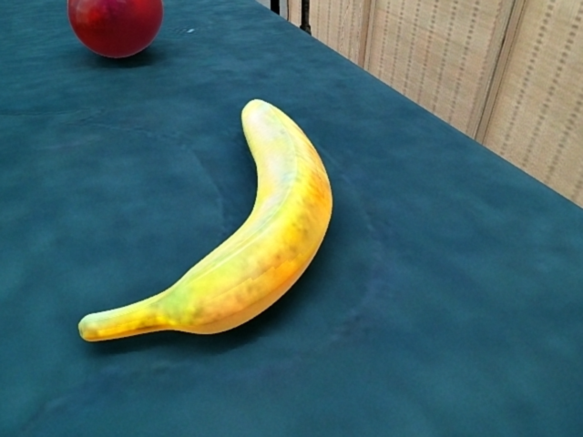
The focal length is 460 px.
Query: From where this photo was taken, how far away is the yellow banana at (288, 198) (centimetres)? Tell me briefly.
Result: The estimated depth of the yellow banana at (288, 198) from the camera is 20cm.
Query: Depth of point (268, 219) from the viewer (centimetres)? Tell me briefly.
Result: The camera is separated from point (268, 219) by 19cm.
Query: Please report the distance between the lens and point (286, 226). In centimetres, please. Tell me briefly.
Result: From where the picture was taken, point (286, 226) is about 19cm away.
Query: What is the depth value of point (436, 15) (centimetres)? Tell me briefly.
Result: Point (436, 15) is at a depth of 100cm.
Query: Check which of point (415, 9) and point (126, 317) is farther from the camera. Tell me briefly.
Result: Of point (415, 9) and point (126, 317), the one farther from the camera is point (415, 9).
